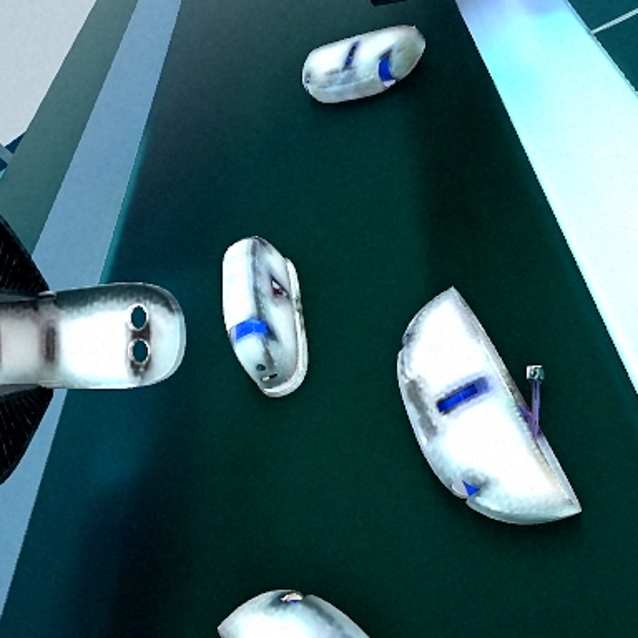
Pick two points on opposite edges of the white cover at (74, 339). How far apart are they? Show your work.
True size ≈ 3.2 cm
Endpoints: (74, 287), (74, 388)
Size in the image = 388 − 287 = 101 px
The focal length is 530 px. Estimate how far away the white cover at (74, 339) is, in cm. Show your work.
Distance = focal length × true size / size in the image = 530 × 3.2 / 101 = 16.8 cm
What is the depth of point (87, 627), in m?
0.265
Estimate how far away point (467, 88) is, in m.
0.329
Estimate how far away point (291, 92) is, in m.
0.457
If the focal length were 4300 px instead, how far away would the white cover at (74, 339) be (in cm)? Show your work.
Distance = focal length × true size / size in the image = 4300 × 3.2 / 101 = 136.2 cm
